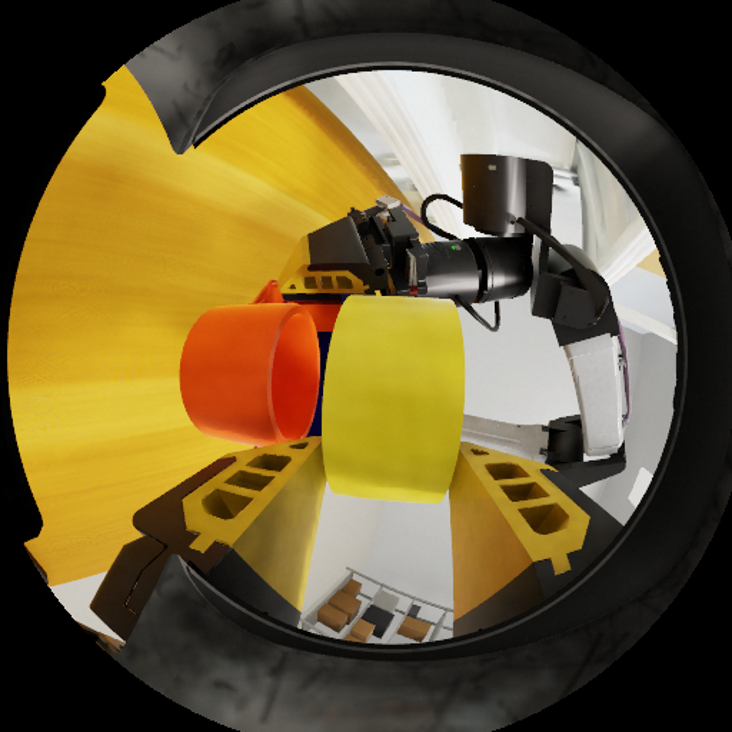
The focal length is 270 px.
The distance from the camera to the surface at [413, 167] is 11.3 inches.
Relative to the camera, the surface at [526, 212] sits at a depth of 5.8 inches.
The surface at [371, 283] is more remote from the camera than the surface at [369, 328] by 2.6 inches.
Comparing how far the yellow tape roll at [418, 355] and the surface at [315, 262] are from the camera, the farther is the surface at [315, 262].
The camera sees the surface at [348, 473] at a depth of 3.5 inches.
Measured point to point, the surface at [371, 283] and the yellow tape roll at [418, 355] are 3.5 inches apart.
